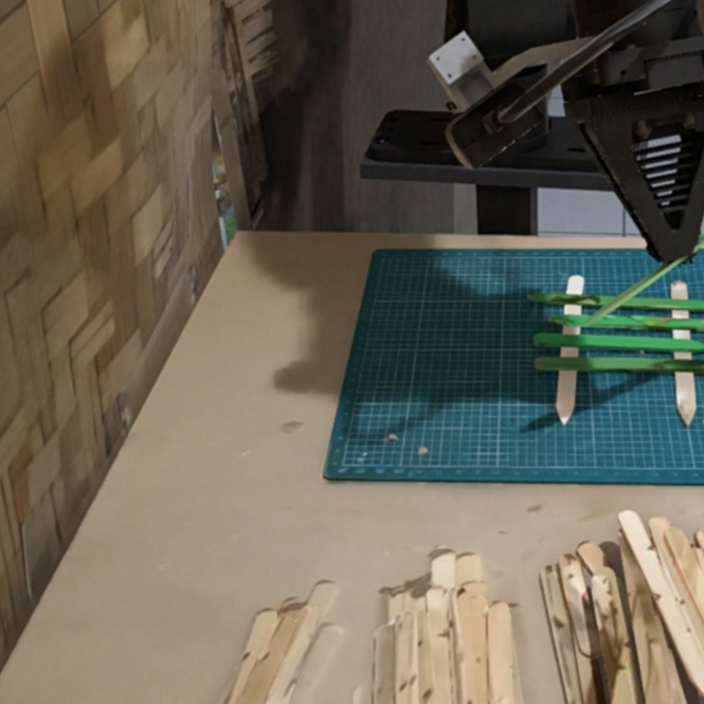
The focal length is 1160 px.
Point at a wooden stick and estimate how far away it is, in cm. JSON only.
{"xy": [687, 570], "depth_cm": 50.8}
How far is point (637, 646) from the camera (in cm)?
47.5
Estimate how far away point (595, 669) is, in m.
0.486
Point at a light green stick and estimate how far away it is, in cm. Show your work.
Position in the image: (618, 301)
Edges: (583, 325), (679, 258)
Span in pixels = sqrt((679 - 583)**2 + (325 - 258)**2) = 117 px
True span ~ 5.6 cm
Distance = focal length * true span / span in pixels = 1160 * 5.6 / 117 = 55.5 cm
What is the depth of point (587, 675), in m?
0.482
